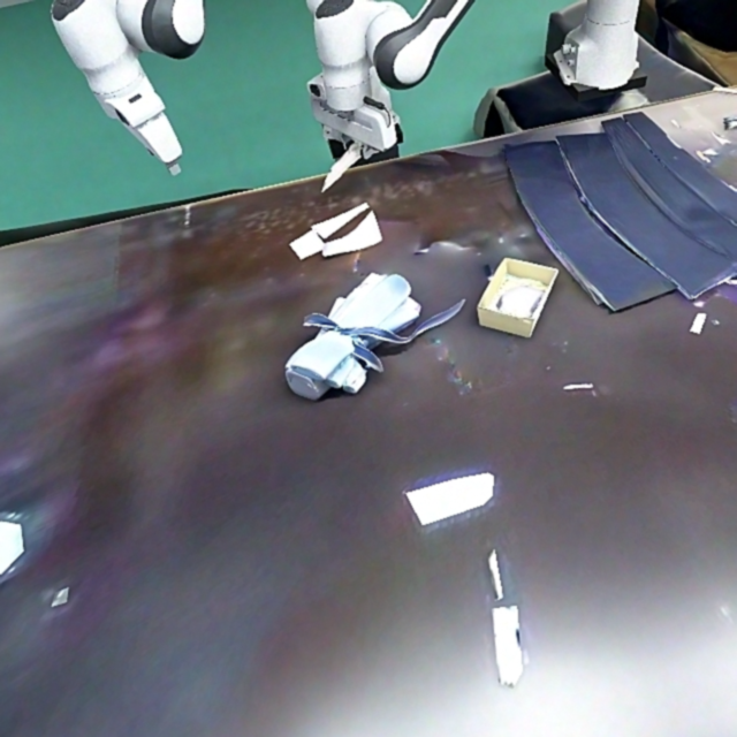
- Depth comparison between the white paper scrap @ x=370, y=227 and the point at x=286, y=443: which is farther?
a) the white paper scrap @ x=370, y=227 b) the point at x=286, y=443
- a) the white paper scrap @ x=370, y=227
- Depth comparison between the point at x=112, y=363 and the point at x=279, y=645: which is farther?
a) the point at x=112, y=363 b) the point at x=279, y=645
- a) the point at x=112, y=363
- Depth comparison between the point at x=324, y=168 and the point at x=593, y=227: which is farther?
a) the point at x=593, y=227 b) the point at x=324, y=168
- b) the point at x=324, y=168
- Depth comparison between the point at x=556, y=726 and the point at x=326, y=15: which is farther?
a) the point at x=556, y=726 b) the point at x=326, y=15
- b) the point at x=326, y=15
